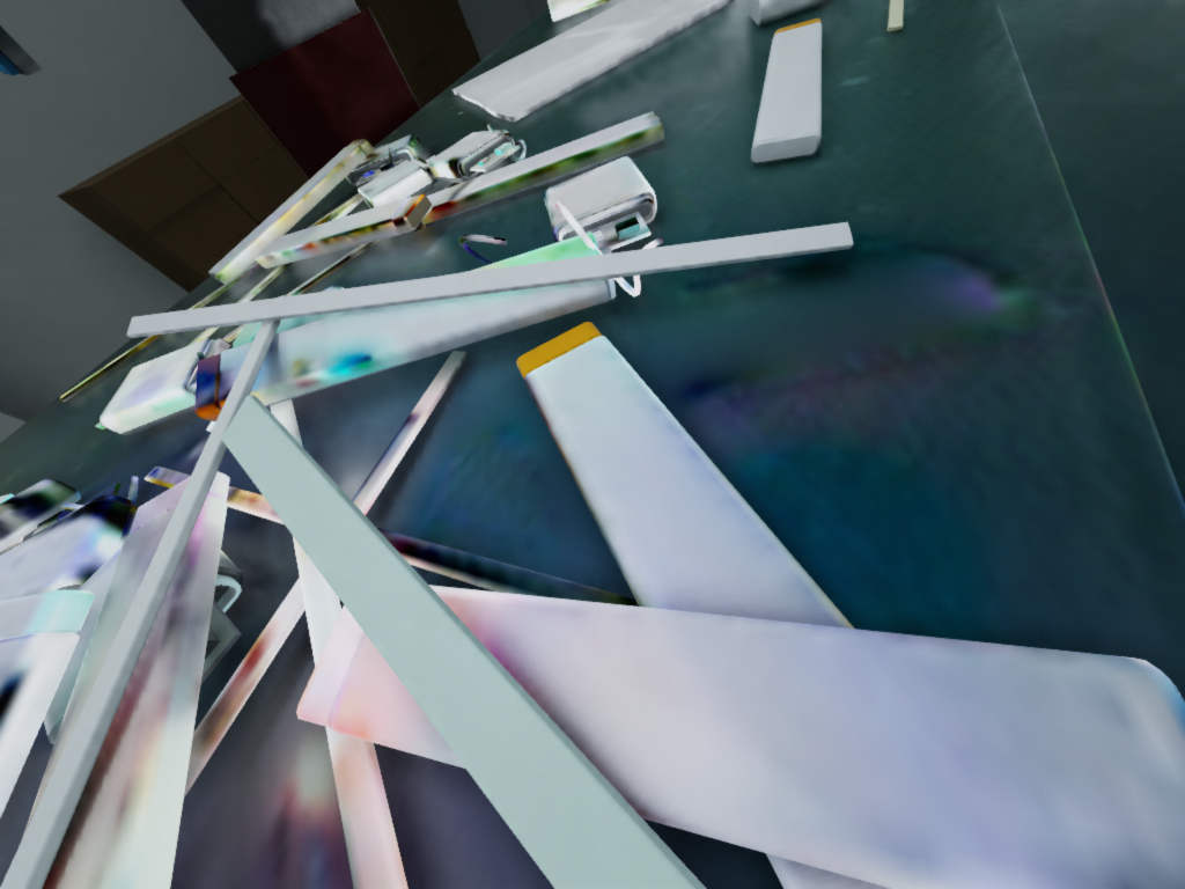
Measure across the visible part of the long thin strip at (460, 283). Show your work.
True size ≈ 23.7 cm
Endpoints: (129, 325), (851, 235)
Size in pixels = √((851 − 129)² + (325 − 235)²) = 728 px
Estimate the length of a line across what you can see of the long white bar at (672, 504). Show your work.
True size ≈ 2.7 cm
Endpoints: (613, 555), (716, 467)
Size in pixels = √((716 − 613)² + (555 − 467)²) = 135 px
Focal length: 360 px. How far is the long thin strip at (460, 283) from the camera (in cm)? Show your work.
Distance from the camera = focal length × true size ÷ size in pixels = 360 × 23.7 ÷ 728 = 11.7 cm
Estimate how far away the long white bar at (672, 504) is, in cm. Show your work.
Distance from the camera = focal length × true size ÷ size in pixels = 360 × 2.7 ÷ 135 = 7.2 cm
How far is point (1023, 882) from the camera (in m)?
0.033
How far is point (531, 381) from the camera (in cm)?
10.1
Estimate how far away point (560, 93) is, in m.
0.268
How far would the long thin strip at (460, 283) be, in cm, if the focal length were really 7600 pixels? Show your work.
Distance from the camera = focal length × true size ÷ size in pixels = 7600 × 23.7 ÷ 728 = 247.4 cm
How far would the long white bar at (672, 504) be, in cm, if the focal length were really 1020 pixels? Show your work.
Distance from the camera = focal length × true size ÷ size in pixels = 1020 × 2.7 ÷ 135 = 20.4 cm
